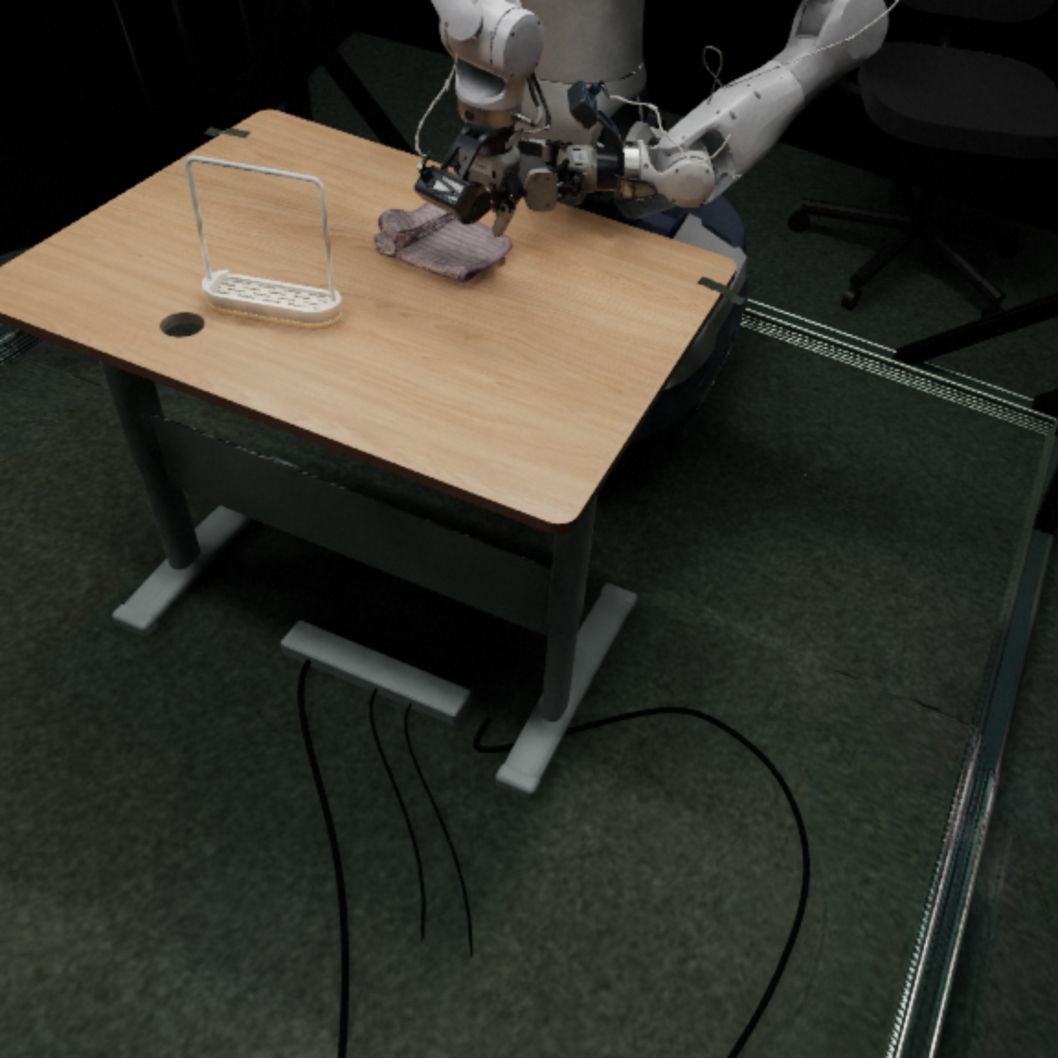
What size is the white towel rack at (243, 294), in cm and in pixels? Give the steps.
Real span ~ 18.7 cm
Edge pixels: (254, 165), (276, 323)
Span in the image = sqrt((276 - 254)**2 + (323 - 165)**2) = 160 px
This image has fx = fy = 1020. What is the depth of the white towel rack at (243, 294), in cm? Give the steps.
Depth = focal length * real span / span in the image = 1020 * 18.7 / 160 = 119.2 cm
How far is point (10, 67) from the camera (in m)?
2.13
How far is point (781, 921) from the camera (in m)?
1.47
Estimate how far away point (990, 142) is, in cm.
227.7
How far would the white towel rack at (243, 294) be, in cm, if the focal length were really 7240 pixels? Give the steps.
Depth = focal length * real span / span in the image = 7240 * 18.7 / 160 = 846.2 cm
